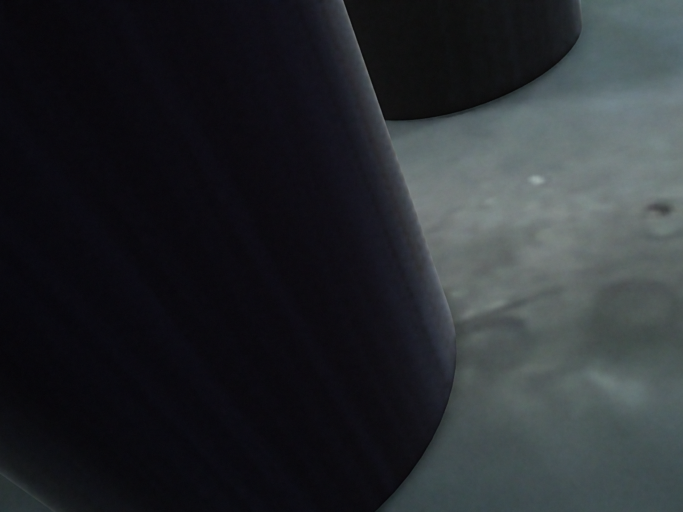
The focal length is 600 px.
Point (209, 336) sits 0.082 m from the camera.
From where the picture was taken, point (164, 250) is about 0.073 m away.
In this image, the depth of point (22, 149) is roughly 0.061 m.
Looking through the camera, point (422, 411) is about 0.122 m away.
